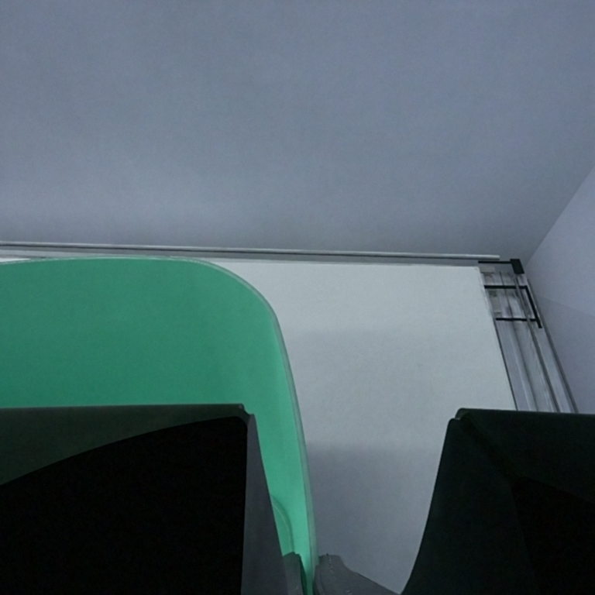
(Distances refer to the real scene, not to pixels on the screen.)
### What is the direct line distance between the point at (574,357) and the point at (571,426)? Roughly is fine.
I'd say 47 centimeters.

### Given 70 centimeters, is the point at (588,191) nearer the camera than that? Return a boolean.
True

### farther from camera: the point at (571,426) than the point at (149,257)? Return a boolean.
False

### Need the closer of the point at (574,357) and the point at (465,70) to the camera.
The point at (465,70), I think.

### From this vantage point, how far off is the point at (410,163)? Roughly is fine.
Roughly 39 centimeters.

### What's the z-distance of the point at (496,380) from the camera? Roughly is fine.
39 centimeters from the camera.

